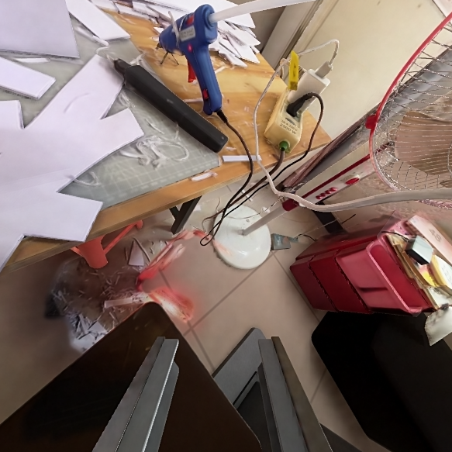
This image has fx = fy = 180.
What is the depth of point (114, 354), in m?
0.324
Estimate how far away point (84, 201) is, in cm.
13.9
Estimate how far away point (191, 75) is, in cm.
24.9
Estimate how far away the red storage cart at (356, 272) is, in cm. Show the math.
True size ≈ 48.1 cm
Opposite edges: (342, 229), (370, 313)
Size in the image = √((370 - 342)² + (313 - 229)²) = 89 px
Depth = focal length × true size / size in the image = 180 × 48.1 / 89 = 97.3 cm
